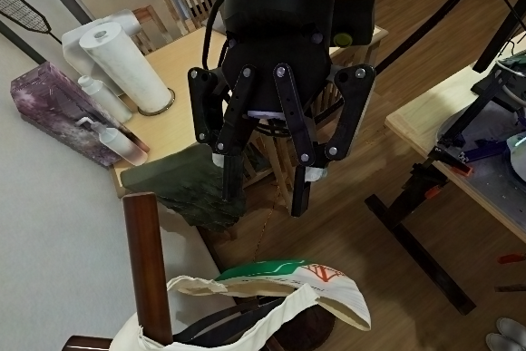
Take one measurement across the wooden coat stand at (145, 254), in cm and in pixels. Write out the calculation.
Physical size ~ 9.8 cm
Edge pixels: (138, 193), (156, 341)
Size in the image = sqrt((156 - 138)**2 + (341 - 193)**2) = 149 px
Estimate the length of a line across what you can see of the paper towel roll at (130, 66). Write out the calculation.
Physical size ~ 13.4 cm
Edge pixels: (114, 81), (143, 56)
Size in the image = sqrt((143 - 114)**2 + (81 - 56)**2) = 38 px
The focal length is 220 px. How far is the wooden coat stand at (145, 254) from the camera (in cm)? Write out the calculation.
Distance from the camera = focal length * physical size / size in the image = 220 * 9.8 / 149 = 14.5 cm
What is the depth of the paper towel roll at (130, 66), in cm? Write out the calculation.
Distance from the camera = focal length * physical size / size in the image = 220 * 13.4 / 38 = 77.6 cm
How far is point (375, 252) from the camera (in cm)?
127.0
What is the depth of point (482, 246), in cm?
121.2
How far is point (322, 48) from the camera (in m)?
0.14
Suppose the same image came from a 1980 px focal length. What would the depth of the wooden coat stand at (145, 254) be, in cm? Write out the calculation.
Distance from the camera = focal length * physical size / size in the image = 1980 * 9.8 / 149 = 130.2 cm
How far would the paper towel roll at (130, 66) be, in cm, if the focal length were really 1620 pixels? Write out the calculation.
Distance from the camera = focal length * physical size / size in the image = 1620 * 13.4 / 38 = 571.3 cm
